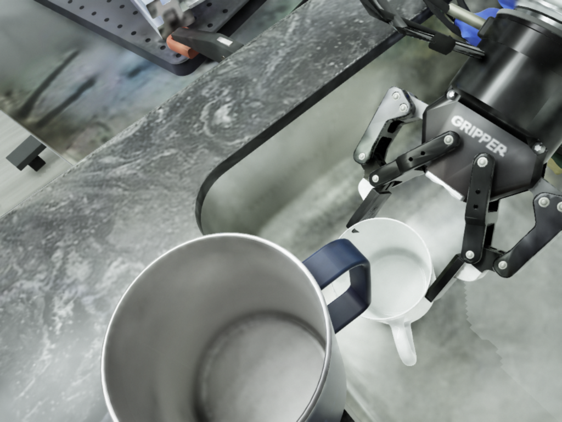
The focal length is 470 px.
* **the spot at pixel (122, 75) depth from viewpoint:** 53 centimetres
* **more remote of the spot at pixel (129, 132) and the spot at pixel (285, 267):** the spot at pixel (129, 132)
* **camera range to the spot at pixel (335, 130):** 42 centimetres
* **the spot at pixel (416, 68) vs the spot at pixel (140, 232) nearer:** the spot at pixel (140, 232)
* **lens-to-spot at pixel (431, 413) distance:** 37 centimetres
